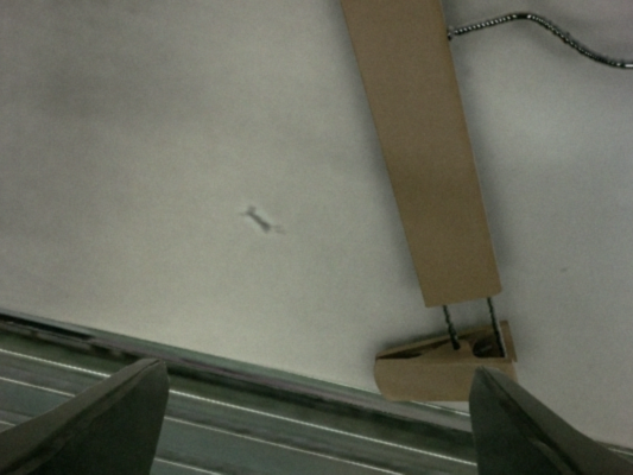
The actual distance between the empty wooden hanger at pixel 421,113 and the surface at 419,340 is close to 10.4cm.
Between the surface at 233,325 and the empty wooden hanger at pixel 421,113, the one more in the foreground is the empty wooden hanger at pixel 421,113.
A straight line from the surface at 17,81 to the surface at 233,325 would be 12.7cm long.
Of the surface at 261,181 and the surface at 271,462, the one farther from the camera is the surface at 271,462.
In the comparison between the surface at 517,132 and the surface at 211,458, the closer to the camera is the surface at 517,132.
